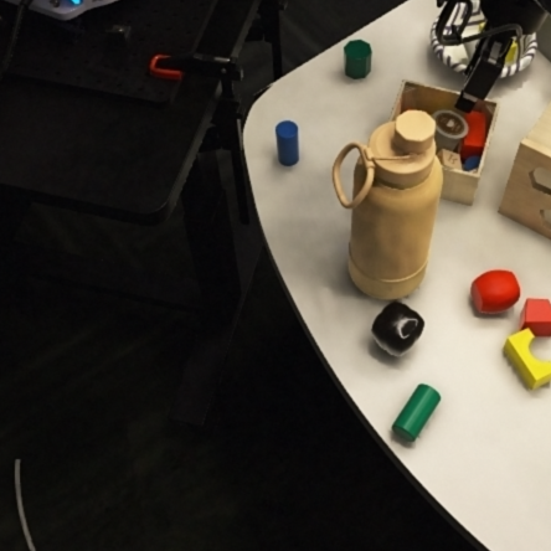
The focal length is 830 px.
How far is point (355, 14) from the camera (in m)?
2.313
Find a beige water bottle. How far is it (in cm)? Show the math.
Position in the image: (400, 269)
Opposite edges: (351, 217), (432, 232)
Size in pixels = √((432 - 351)² + (232 - 217)²) = 82 px
Physical size ≈ 9.1 cm
Distance from the camera = focal length × physical size / size in pixels = 830 × 9.1 / 82 = 92.1 cm
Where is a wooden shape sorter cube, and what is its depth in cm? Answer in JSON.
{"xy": [544, 165], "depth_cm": 95.5}
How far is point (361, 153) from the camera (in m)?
0.824
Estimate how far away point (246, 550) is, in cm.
158.2
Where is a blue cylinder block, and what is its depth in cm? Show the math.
Position in the image: (286, 144)
Opposite edges: (287, 120), (287, 166)
Size in pixels = 166 - 120 = 46 px
Physical size ≈ 6.3 cm
Distance from the camera = focal length × physical size / size in pixels = 830 × 6.3 / 46 = 113.7 cm
